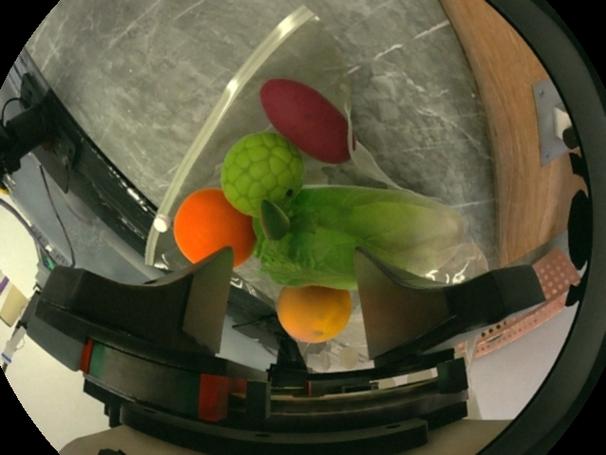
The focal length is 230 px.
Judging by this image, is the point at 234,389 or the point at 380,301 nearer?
the point at 234,389

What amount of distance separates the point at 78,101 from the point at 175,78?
0.164 m

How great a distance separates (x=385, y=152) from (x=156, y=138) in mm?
231

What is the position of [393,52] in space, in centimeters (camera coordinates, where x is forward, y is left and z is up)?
(13.5, -7.2, 13.8)

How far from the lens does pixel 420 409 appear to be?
0.088ft

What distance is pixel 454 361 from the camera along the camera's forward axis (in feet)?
0.088

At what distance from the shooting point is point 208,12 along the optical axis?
11.7 cm

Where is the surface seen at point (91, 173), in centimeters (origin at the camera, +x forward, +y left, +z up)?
(22.1, 30.2, 7.6)

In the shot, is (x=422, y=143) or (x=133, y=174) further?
(x=133, y=174)

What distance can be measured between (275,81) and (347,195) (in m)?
0.099

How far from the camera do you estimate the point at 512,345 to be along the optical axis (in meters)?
0.336

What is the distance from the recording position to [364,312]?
127 mm

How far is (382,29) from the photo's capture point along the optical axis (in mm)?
123

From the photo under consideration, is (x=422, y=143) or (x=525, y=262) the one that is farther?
(x=525, y=262)

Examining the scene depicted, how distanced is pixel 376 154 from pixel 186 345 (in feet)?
0.664

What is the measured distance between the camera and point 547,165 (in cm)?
15.0

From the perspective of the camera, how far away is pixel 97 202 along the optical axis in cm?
25.1

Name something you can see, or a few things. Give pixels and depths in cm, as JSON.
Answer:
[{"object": "green fake jalapeno pepper", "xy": [271, 221], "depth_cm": 14.6}, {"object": "light green fake food", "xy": [269, 167], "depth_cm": 14.4}, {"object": "dark red fake food", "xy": [318, 118], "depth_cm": 13.5}]
